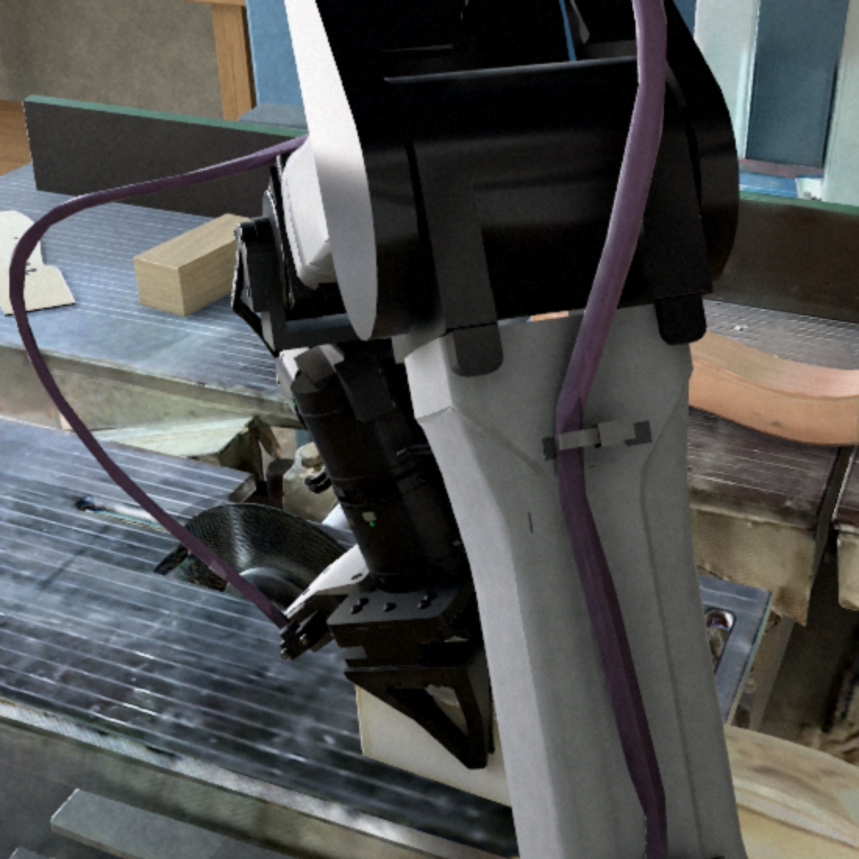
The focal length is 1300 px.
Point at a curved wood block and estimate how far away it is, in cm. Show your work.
Location: (750, 377)
Edges: (773, 435), (788, 361)
Span in pixels = sqrt((788 - 773)**2 + (435 - 361)**2) = 76 px
Physical span ~ 5.8 cm
Distance from the camera = focal length * physical span / span in pixels = 1300 * 5.8 / 76 = 99.2 cm
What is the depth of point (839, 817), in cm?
56.6
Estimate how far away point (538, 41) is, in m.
0.371
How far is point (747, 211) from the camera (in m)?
1.106
